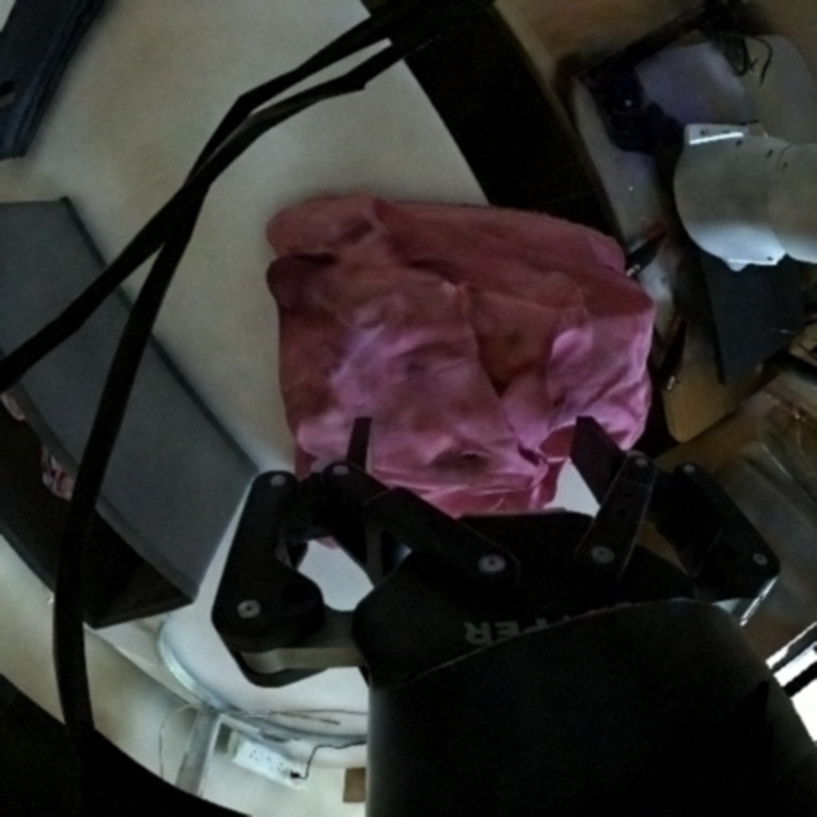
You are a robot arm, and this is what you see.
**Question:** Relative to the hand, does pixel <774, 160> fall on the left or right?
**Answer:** right

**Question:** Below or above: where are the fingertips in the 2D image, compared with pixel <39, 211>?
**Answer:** below

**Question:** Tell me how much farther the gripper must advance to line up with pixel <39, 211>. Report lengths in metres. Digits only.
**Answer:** 0.06

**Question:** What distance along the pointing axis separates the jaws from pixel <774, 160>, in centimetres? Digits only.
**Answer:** 10

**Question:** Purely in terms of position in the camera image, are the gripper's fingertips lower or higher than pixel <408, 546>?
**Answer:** higher

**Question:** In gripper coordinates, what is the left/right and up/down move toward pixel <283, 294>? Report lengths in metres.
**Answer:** left by 0.08, up by 0.06

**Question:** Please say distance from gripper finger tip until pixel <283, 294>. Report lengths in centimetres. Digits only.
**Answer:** 10

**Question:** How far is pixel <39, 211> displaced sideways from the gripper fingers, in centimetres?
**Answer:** left by 29

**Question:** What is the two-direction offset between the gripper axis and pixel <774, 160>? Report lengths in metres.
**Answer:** right by 0.29, up by 0.20

